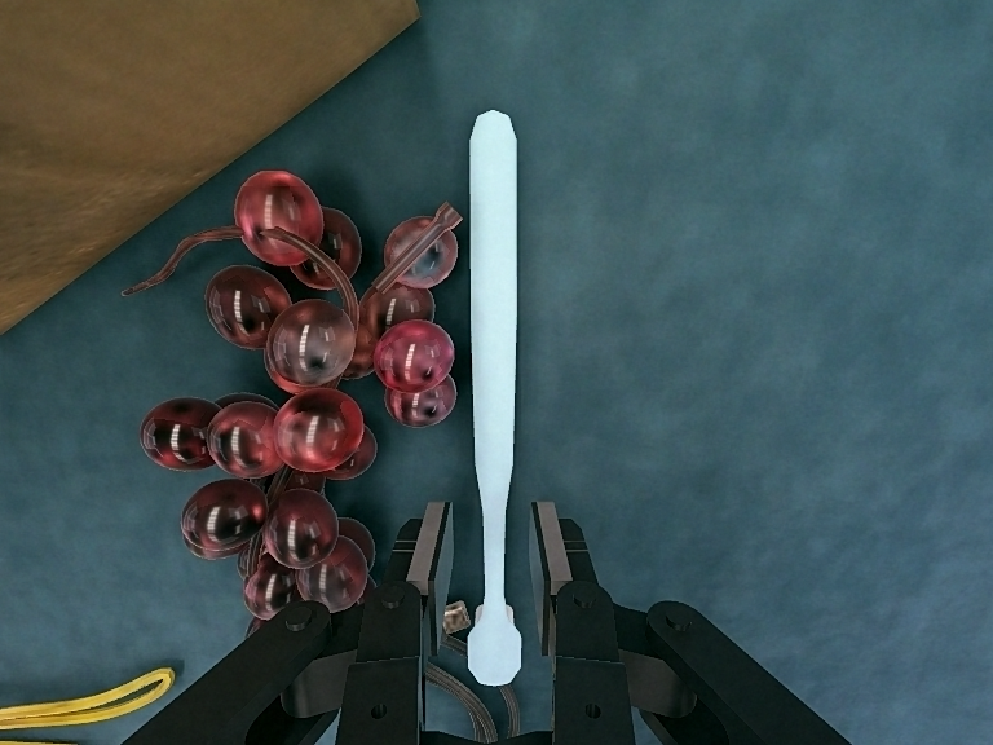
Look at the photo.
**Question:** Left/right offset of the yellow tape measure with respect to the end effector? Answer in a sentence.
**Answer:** I need to move sideways to line up with the yellow tape measure, and the move is 16.8 cm left.

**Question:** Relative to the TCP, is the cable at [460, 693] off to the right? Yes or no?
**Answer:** No.

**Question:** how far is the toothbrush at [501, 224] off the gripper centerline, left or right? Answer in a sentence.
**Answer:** The side offset from the fingertips to the toothbrush works out to 0.3 cm right.

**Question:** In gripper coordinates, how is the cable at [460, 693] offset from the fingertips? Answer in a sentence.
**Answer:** Move the gripper 1.2 cm left, 8.4 cm down and 2.2 cm forward.

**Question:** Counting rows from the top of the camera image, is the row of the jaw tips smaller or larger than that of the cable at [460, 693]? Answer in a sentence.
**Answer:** The row number is smaller for the jaw tips.

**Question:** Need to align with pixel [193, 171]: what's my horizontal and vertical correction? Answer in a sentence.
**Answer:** To aim the arm at pixel [193, 171], jog it 7.9 cm left and 10.3 cm up.

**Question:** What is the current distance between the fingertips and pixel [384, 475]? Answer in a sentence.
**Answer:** The Euclidean distance from the gripper fingertips to pixel [384, 475] is 4.7 cm.

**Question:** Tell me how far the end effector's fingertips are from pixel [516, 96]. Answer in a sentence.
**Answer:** From the end effector fingertips to pixel [516, 96] it is 12.7 cm.

